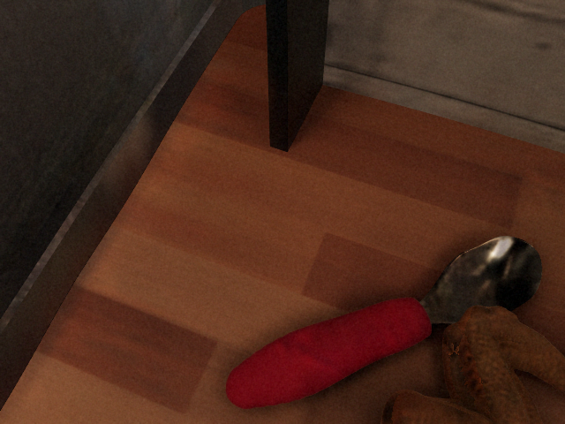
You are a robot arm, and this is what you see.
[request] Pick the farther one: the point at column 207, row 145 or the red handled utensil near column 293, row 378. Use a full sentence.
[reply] Of the pair the point at column 207, row 145 and the red handled utensil near column 293, row 378, the one farther out is the point at column 207, row 145.
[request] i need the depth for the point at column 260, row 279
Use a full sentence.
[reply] From the lens, the point at column 260, row 279 is about 22.4 centimeters away.
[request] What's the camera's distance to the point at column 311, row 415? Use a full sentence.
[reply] Relative to the camera, the point at column 311, row 415 sits at a depth of 19.8 centimeters.
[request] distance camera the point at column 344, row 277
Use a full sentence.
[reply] Seen from the camera, the point at column 344, row 277 lies at a depth of 22.4 centimeters.
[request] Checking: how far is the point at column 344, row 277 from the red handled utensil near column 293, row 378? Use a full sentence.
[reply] The vector from the point at column 344, row 277 to the red handled utensil near column 293, row 378 has a length of 5.0 centimeters.
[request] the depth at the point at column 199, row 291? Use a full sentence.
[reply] The depth at the point at column 199, row 291 is 22.1 centimeters.
